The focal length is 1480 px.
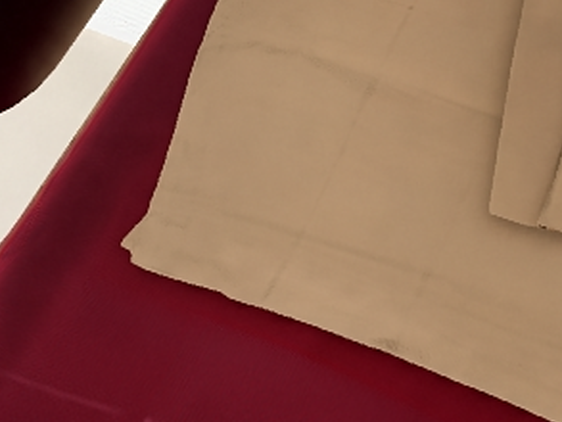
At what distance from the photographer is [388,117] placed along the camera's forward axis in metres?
0.654

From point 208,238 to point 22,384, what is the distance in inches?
3.83

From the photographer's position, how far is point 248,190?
2.136 feet

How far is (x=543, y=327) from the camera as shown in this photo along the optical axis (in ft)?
1.943

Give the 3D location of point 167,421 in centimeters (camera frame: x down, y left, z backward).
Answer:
(8.5, 4.5, -61.3)

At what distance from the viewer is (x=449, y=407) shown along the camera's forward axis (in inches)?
23.27

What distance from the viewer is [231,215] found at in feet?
2.122

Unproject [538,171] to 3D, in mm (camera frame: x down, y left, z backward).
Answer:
(-17, -109, -621)

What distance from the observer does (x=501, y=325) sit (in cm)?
59.6

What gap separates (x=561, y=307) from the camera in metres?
0.595

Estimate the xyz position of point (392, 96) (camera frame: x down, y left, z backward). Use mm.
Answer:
(-51, -50, -659)

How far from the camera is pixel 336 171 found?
0.646m

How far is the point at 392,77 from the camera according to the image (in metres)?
0.663
